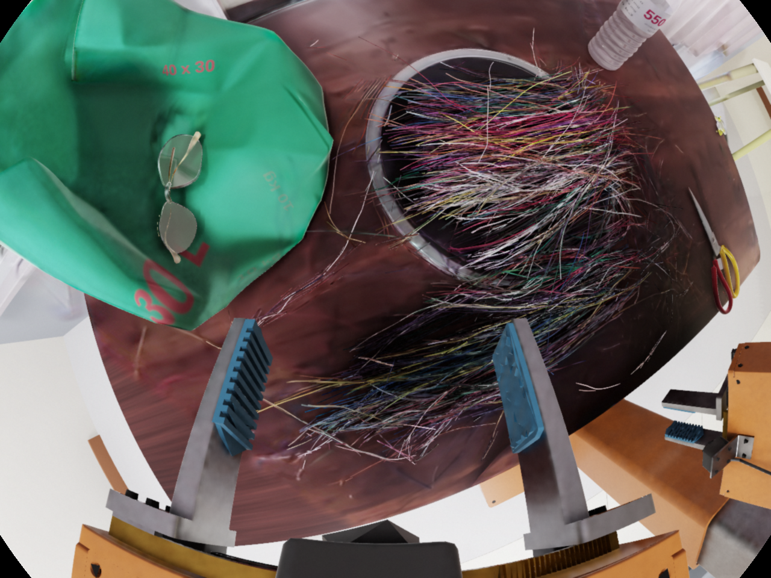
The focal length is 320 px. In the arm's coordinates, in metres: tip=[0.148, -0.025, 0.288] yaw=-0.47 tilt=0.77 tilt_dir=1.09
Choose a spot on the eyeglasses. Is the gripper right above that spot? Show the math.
Eyeglasses: pixel (173, 226)
Going straight down, the gripper lands at: (382, 310)
Offset right in the image ≈ -0.192 m
Offset up in the image ≈ 0.078 m
Image right, in the arm's axes = (cos(yaw), sin(yaw)) = (cos(-0.47), sin(-0.47)) = (0.892, -0.453)
Image up, in the arm's axes = (-sin(yaw), cos(yaw)) = (0.453, 0.892)
Move = offset right × image right + offset up × image up = -0.192 × (0.892, -0.453) + 0.078 × (0.453, 0.892) = (-0.136, 0.157) m
Goal = tip + move = (0.148, -0.025) + (-0.136, 0.157) = (0.012, 0.132) m
Length of the move = √((-0.136)² + 0.157²) = 0.208 m
Lined up (within 0.02 m)? 0.208 ≥ 0.02, so no
